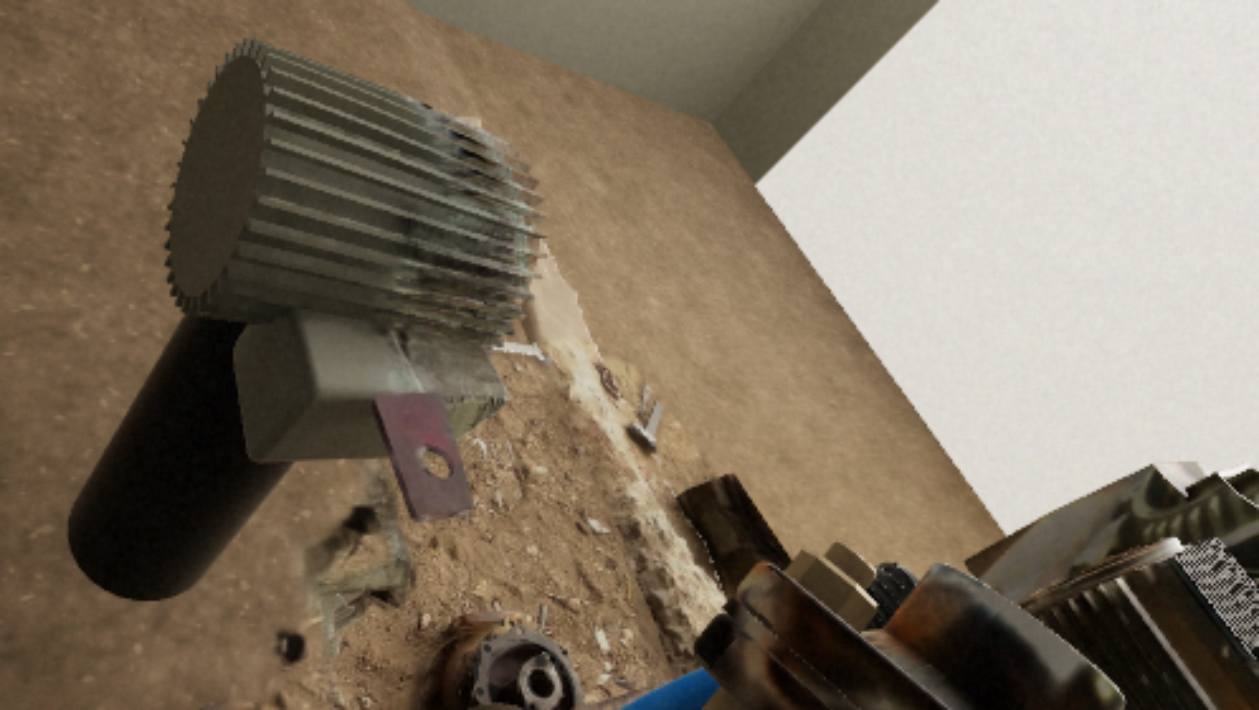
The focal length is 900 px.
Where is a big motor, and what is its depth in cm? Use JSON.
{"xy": [290, 193], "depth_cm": 73.1}
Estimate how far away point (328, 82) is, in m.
0.805
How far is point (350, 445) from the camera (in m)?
0.827
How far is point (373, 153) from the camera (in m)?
0.780
